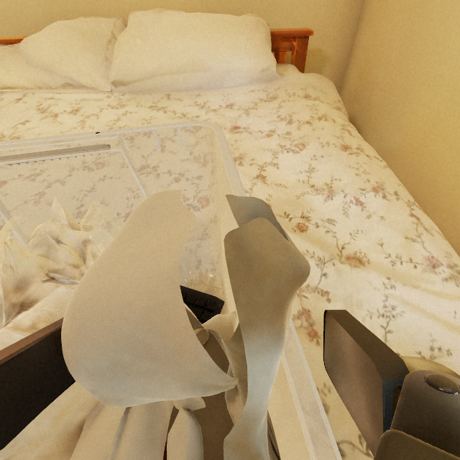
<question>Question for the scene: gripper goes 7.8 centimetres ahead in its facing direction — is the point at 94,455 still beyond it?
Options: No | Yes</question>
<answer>No</answer>
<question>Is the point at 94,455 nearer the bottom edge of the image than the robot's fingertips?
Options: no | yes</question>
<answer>yes</answer>
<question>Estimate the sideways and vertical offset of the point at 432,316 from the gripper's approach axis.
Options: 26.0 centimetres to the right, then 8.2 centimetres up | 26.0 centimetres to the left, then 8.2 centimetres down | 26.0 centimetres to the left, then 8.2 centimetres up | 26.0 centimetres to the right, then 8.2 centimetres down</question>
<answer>26.0 centimetres to the right, then 8.2 centimetres down</answer>
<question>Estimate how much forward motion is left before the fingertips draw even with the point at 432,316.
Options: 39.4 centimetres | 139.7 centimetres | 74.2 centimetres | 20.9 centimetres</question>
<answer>20.9 centimetres</answer>
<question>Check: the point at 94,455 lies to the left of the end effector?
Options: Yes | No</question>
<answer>Yes</answer>
